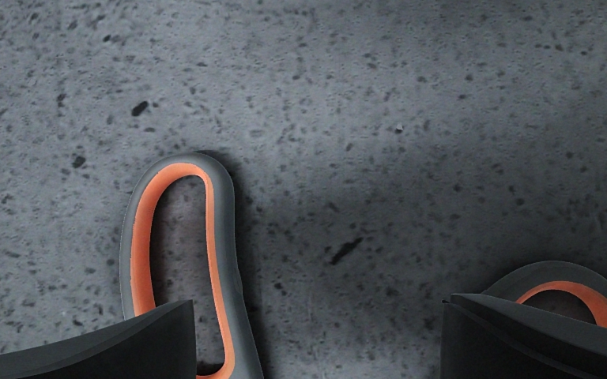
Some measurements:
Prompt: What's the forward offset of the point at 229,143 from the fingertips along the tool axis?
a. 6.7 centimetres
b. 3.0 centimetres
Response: a

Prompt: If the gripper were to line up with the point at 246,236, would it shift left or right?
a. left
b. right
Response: a

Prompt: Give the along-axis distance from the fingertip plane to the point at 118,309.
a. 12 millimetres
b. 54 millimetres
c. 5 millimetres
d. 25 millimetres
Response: b

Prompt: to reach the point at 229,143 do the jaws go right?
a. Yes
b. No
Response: b

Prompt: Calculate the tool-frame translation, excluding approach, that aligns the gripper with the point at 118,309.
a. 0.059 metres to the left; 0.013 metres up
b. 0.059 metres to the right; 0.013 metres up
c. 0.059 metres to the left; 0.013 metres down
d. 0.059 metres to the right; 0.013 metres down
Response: c

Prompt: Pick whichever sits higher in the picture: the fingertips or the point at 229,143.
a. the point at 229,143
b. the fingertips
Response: a

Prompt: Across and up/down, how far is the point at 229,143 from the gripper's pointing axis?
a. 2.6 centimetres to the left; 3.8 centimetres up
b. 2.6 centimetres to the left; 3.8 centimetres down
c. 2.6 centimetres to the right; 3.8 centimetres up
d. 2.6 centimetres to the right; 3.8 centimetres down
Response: a

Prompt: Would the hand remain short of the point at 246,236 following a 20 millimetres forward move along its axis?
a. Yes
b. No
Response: a

